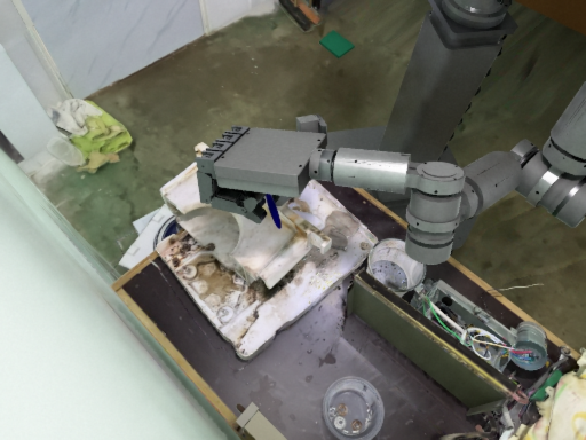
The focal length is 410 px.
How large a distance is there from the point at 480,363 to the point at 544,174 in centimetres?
29.2

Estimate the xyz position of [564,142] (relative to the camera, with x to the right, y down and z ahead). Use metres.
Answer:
(0.366, -0.104, 0.549)

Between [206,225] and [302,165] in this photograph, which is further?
[206,225]

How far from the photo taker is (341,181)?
0.525 meters

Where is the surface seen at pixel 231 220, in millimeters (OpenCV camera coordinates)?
(-137, 1, 915)

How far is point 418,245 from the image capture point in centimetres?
52.7

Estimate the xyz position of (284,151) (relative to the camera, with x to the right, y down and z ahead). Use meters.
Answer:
(-0.012, -0.092, 0.551)

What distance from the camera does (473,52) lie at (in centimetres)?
90.0

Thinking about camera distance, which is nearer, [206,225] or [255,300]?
[255,300]

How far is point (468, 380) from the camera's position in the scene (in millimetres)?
647

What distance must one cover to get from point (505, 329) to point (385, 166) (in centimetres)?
48.8

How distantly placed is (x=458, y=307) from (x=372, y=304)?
251 mm

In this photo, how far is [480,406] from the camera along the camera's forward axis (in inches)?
27.32

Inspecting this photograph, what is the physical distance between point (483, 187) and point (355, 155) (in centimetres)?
17.9

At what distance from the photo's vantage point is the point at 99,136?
6.381 ft

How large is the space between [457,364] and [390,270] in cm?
26.5

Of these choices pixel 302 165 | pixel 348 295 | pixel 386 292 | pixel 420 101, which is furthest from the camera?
pixel 420 101

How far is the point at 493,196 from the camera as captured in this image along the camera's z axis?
0.554 metres

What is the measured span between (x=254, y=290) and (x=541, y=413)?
588 mm

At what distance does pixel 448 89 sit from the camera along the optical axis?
99.0 cm

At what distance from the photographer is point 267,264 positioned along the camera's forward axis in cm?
76.4

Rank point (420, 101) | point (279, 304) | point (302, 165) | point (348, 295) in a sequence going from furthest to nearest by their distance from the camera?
point (420, 101) → point (279, 304) → point (348, 295) → point (302, 165)

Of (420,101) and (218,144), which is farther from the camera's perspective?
(420,101)
